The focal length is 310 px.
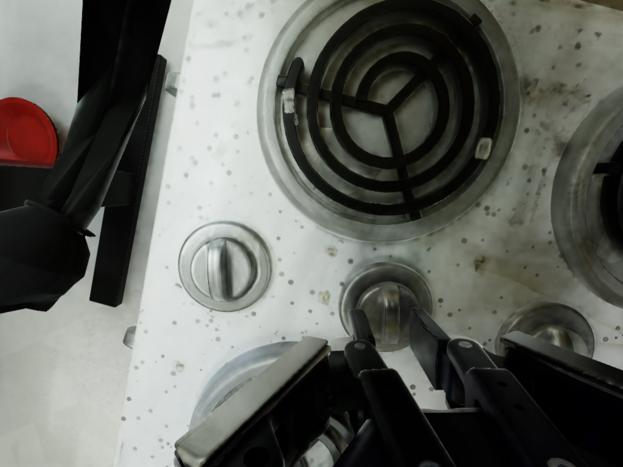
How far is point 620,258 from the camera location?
170 millimetres

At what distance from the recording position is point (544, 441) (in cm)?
6.7

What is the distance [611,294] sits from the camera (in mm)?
169

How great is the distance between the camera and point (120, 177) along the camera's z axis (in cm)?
65.8

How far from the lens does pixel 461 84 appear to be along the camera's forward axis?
0.15 m

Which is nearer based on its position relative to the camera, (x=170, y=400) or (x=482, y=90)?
(x=482, y=90)

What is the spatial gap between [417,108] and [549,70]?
0.07m

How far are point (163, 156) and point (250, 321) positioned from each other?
674 millimetres

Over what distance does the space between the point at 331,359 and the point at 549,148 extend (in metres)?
0.16

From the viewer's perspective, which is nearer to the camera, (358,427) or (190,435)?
(190,435)

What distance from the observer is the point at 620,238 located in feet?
0.51

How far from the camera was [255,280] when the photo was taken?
0.579 feet

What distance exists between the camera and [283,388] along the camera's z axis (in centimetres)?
9.2

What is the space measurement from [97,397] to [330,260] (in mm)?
980

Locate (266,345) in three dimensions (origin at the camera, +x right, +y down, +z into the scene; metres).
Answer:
(-0.027, 0.067, 0.188)

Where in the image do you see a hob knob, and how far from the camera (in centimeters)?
(229, 257), 16.9 centimeters

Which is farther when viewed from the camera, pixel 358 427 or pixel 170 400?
pixel 170 400

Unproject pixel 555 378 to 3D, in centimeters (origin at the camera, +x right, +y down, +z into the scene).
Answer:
(7.7, 4.6, 9.8)
